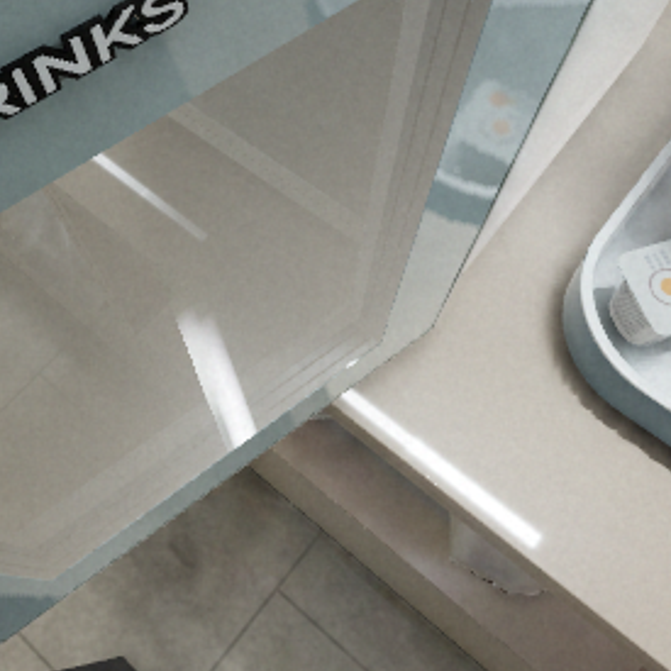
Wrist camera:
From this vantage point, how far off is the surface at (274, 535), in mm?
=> 1354 millimeters
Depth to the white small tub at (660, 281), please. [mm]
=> 516 millimeters
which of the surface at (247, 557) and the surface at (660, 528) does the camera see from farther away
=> the surface at (247, 557)
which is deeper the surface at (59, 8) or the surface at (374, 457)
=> the surface at (374, 457)
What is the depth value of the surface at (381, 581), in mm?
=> 1338 millimeters
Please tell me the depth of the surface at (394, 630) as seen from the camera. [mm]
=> 1310 millimeters
